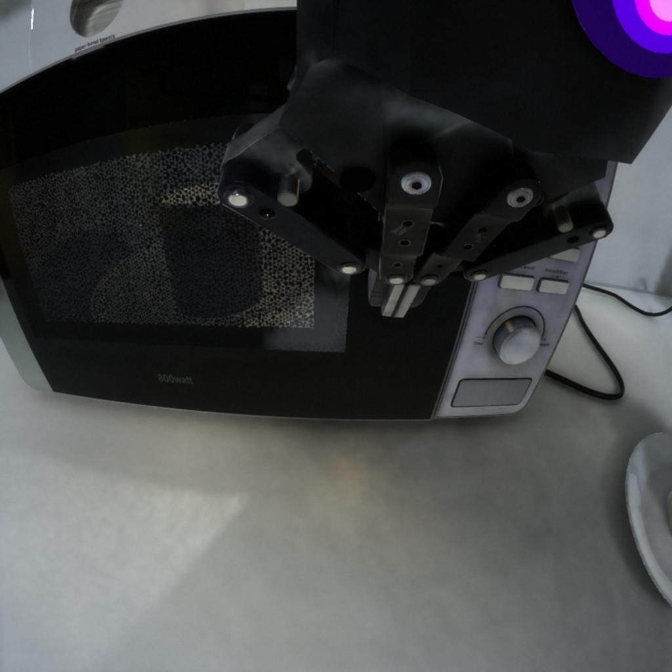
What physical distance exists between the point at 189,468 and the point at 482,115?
0.239 m

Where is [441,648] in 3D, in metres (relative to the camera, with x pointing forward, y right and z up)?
(0.117, 0.055, -0.161)

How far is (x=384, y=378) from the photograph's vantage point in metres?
0.211

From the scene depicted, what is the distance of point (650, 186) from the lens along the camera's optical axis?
395mm

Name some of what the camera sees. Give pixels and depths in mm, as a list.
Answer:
- black power cord (576, 384): 277 mm

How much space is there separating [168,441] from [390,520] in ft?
0.536

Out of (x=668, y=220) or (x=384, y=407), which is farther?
(x=668, y=220)

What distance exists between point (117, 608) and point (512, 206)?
249 mm

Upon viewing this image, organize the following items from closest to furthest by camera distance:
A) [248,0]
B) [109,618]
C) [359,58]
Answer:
[359,58] < [109,618] < [248,0]

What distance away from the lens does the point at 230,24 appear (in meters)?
0.097

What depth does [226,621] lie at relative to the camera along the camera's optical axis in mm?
127

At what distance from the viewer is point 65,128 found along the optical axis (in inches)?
4.49

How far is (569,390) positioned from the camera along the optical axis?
281 mm

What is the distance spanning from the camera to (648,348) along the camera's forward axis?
0.348 meters

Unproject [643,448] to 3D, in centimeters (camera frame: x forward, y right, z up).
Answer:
(19.5, 26.2, -9.6)

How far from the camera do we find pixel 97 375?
0.212 m

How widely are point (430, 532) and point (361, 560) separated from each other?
0.149 feet

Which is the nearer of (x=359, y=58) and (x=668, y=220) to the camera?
(x=359, y=58)
